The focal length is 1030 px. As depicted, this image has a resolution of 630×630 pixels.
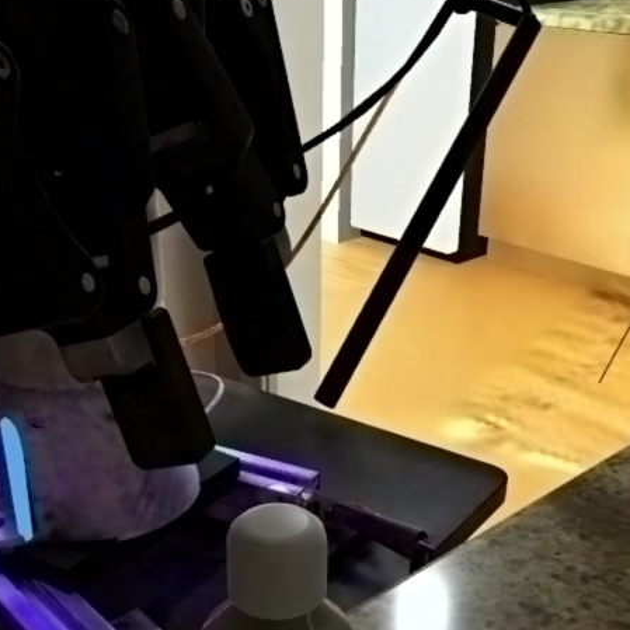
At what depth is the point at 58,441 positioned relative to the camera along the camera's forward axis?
0.616 metres

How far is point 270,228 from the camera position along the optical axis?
28.7 centimetres

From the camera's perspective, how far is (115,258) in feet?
0.751

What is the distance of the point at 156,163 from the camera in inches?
11.12

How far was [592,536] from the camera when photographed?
1.864ft

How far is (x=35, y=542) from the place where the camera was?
63.0 centimetres

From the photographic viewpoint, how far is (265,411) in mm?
972

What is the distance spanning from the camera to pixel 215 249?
296 mm
